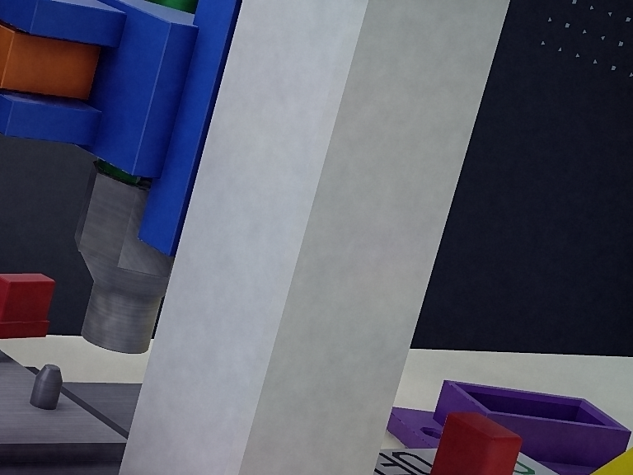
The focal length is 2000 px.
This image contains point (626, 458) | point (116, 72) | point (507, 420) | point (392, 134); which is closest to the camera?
point (392, 134)

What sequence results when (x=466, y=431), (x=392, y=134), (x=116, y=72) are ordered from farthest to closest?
(x=466, y=431)
(x=116, y=72)
(x=392, y=134)

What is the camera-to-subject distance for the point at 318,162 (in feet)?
1.34

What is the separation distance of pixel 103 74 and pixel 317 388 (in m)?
0.09

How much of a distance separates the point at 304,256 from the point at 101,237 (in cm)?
7.7

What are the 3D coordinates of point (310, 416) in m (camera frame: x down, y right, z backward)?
(0.038, -0.001, -0.431)

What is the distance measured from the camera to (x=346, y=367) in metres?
0.43

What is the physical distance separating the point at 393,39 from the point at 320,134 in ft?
0.08

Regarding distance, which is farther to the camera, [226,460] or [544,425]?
[544,425]

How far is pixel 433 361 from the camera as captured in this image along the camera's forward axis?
2.900 feet

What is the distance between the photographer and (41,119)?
0.44 m

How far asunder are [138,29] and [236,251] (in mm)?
57

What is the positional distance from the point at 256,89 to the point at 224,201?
0.03 meters

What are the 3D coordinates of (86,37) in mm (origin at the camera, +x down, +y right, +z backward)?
(-44, -51, -441)

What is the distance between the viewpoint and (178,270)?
1.441ft

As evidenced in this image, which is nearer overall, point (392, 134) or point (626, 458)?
point (392, 134)

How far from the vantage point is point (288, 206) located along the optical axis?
414 millimetres

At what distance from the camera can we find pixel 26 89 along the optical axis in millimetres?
442

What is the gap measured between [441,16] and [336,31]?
0.98 inches

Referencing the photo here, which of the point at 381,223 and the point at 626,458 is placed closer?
the point at 381,223

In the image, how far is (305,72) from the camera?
41.2 cm

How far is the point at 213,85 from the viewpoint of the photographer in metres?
0.43

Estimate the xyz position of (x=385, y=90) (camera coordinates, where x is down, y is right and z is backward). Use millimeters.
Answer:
(-30, 14, -414)
